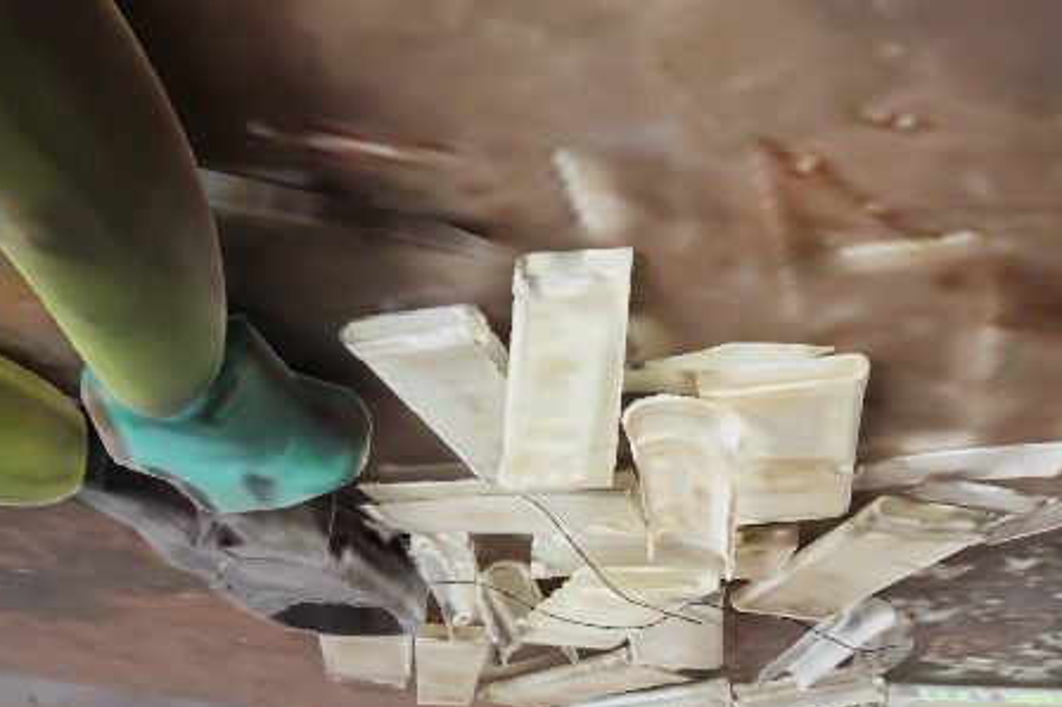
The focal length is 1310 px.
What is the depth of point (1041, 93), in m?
0.104
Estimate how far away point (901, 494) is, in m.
0.168
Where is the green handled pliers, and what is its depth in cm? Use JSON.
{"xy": [214, 489], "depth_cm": 15.1}
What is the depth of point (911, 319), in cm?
13.3
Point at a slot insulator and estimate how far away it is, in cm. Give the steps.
Position in the image: (579, 354)
Edge pixels: (509, 364), (623, 372)
Size in pixels = √((623 − 509)² + (372 − 364)²) = 114 px
True size ≈ 1.2 cm
Depth = focal length × true size ÷ size in pixels = 1310 × 1.2 ÷ 114 = 13.8 cm
